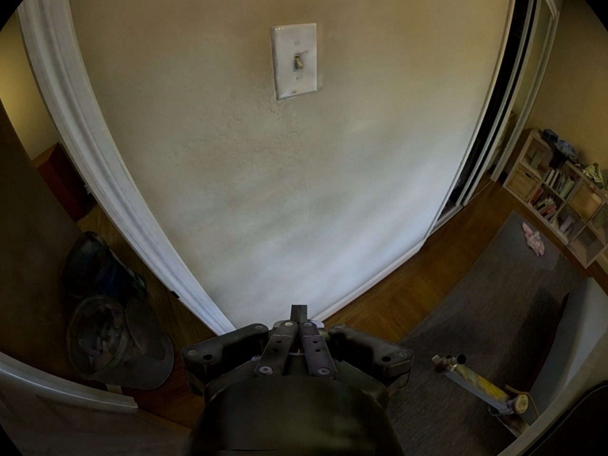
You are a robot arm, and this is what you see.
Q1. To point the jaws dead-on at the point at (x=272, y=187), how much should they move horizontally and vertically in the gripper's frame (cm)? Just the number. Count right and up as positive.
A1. -5.9, 13.3

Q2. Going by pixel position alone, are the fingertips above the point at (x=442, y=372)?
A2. yes

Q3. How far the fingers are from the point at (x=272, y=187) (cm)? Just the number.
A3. 34.3

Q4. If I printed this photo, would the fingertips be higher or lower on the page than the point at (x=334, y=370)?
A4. higher

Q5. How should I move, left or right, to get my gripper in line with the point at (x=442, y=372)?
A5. right

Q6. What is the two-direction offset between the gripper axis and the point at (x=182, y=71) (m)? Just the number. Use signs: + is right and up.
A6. -0.155, 0.273

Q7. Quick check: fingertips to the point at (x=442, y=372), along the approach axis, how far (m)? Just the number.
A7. 0.069

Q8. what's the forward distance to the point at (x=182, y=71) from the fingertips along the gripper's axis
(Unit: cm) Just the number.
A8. 7.6

